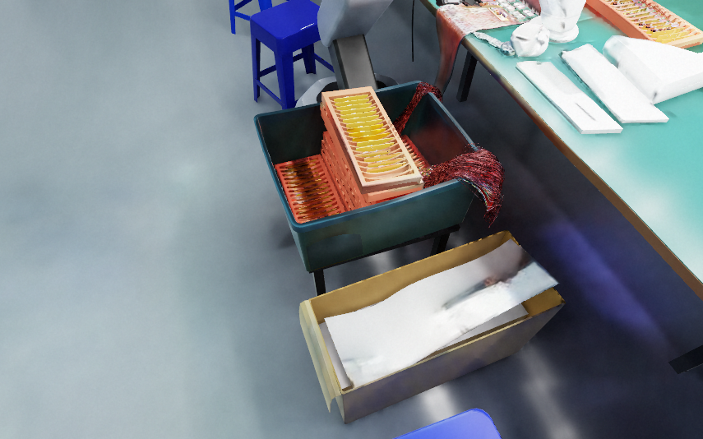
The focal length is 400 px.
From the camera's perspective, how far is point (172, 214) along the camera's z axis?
1.707 meters

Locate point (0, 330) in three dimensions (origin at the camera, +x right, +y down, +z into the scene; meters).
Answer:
(-1.256, 0.398, 1.403)

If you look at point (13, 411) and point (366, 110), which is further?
point (13, 411)

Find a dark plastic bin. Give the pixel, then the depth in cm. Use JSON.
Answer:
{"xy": [289, 140], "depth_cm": 123.6}

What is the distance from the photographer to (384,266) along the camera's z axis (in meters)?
1.559

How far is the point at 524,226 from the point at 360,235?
0.912 metres

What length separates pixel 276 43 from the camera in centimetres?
170.6

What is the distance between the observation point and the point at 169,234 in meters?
1.647

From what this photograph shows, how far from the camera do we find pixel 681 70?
909mm

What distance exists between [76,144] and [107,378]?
1.261 metres

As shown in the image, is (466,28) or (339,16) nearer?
(466,28)

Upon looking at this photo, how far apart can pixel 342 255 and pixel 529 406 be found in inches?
29.85

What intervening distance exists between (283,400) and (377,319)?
0.406m

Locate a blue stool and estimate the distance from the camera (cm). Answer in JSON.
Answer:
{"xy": [282, 30], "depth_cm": 172.2}

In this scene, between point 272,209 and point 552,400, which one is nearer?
point 552,400

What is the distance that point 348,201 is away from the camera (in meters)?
1.155

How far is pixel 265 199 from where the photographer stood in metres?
1.757

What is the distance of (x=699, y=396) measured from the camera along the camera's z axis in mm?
1293

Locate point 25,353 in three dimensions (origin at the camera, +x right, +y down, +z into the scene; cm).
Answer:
(-112.6, 46.0, 135.7)

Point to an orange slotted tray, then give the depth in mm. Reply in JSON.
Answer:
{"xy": [640, 33], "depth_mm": 1055}

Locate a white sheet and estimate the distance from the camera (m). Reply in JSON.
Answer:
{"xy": [423, 307], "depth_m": 1.172}
